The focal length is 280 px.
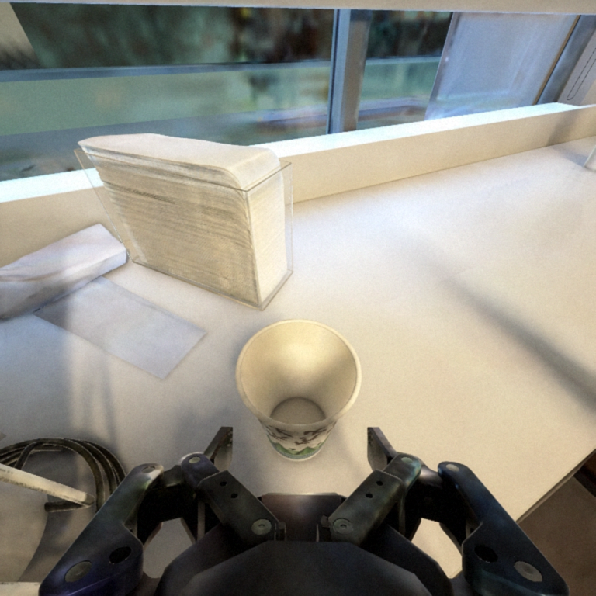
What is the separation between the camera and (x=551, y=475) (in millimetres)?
247

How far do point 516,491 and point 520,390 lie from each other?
109 millimetres

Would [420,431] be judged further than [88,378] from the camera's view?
No

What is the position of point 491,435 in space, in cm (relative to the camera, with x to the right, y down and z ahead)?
(19.0, 13.5, 27.1)

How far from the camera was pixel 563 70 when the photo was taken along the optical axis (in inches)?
35.87

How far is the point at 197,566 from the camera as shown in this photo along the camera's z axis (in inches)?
3.12

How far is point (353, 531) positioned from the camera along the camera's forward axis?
0.084m

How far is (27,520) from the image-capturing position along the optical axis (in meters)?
0.176

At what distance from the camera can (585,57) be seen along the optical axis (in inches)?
34.27

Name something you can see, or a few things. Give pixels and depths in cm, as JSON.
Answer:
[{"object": "black wire paper towel stand", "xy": [75, 495], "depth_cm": 17.6}, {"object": "white patterned paper cup", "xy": [293, 408], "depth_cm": 28.0}, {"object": "flat white paper sheet", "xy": [118, 332], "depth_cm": 35.8}]

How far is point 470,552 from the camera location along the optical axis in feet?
0.265

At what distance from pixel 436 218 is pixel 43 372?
690 mm

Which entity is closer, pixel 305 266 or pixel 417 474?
pixel 417 474

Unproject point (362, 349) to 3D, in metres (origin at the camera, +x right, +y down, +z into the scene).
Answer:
(0.081, 0.064, 0.343)

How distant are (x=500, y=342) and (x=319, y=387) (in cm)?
25.3

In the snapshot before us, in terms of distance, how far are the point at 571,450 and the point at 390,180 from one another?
64.0cm

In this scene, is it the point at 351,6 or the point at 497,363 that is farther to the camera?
the point at 351,6

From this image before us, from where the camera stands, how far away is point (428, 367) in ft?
1.066
